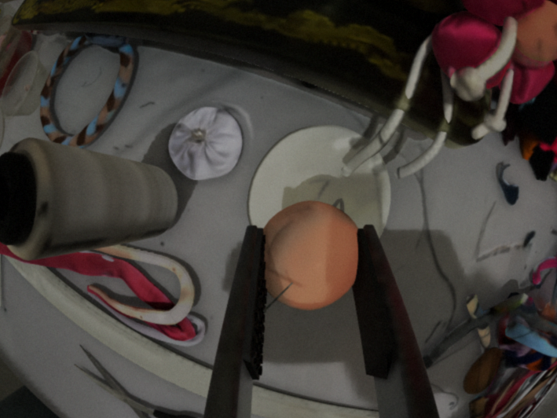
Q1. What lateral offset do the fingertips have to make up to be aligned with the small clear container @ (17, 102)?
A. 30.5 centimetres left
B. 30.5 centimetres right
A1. A

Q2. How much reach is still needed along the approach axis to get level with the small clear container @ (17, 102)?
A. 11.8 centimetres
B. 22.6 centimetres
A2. A

